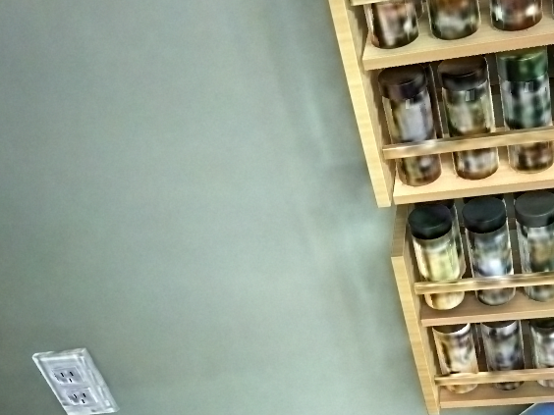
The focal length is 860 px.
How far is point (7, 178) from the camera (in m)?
0.89
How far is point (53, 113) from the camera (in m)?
0.84
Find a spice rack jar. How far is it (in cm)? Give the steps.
Pixel: (492, 260)
Edges: (482, 197), (491, 275)
Size in pixels = sqrt((491 - 482)^2 + (275 - 197)^2) = 79 px
Real size: about 7.5 cm
Distance = focal length * real size / size in pixels = 860 * 7.5 / 79 = 81.6 cm
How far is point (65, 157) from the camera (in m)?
0.87
